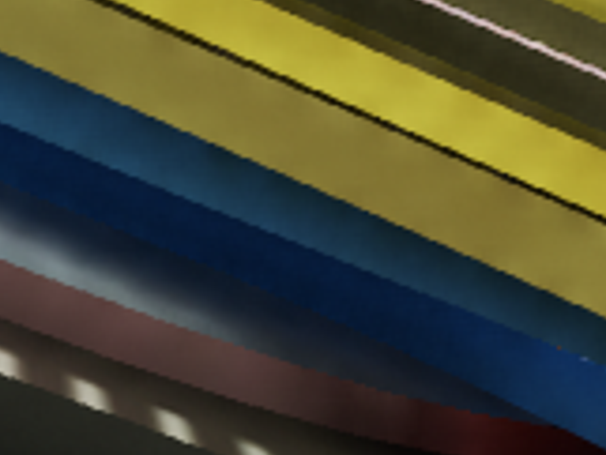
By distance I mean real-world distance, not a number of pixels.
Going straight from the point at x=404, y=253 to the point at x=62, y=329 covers 1 inch.
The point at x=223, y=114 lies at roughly 3 inches from the camera.
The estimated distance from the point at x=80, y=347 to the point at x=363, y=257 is 1 inch.
